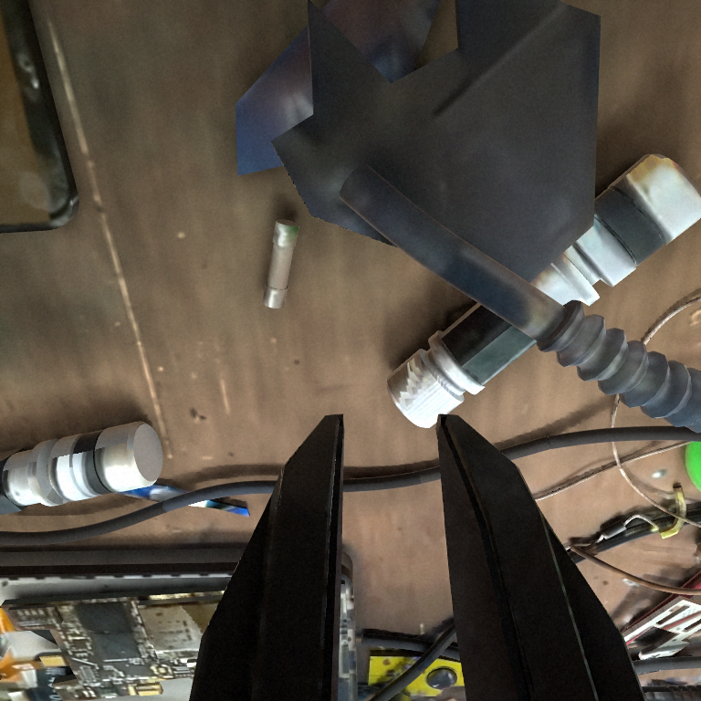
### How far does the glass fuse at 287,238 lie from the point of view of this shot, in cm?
11.4 cm

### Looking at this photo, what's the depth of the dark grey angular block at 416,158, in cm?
6.9 cm

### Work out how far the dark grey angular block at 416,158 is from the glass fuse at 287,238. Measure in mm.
51 mm

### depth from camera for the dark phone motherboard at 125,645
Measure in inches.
6.4 in

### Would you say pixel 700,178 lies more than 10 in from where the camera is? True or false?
false

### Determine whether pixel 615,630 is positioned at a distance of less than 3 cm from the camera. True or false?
false

